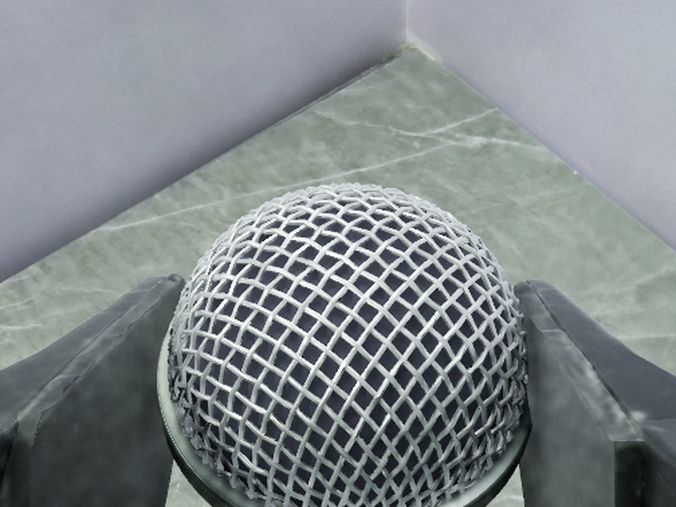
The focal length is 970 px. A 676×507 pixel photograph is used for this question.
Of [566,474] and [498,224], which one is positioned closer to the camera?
[566,474]

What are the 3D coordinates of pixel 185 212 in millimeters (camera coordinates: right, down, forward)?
(-134, -36, 858)

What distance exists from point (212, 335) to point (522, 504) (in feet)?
1.998

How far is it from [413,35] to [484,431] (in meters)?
0.911

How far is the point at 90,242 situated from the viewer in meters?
0.844

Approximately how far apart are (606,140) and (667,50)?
11.8cm

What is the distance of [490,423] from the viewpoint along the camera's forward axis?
4.58 inches

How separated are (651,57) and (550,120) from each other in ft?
0.477

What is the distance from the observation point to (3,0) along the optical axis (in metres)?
0.692

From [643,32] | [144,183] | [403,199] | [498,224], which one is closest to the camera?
[403,199]

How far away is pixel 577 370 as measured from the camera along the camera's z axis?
10.3 centimetres

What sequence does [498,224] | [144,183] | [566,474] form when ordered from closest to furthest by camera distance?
[566,474] < [498,224] < [144,183]

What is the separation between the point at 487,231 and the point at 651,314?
0.500ft

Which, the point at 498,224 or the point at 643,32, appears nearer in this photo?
the point at 643,32

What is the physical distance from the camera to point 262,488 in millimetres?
116

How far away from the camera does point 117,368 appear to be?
0.115 metres

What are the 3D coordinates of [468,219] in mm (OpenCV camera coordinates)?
(114, -30, 837)

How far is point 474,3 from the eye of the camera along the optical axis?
0.888 m

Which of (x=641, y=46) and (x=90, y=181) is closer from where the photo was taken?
(x=641, y=46)

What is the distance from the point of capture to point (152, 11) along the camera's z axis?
30.76 inches

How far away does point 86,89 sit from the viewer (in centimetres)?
79.0

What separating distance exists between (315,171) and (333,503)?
77.2 cm

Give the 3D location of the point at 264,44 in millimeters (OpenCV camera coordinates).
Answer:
(-66, -190, 885)
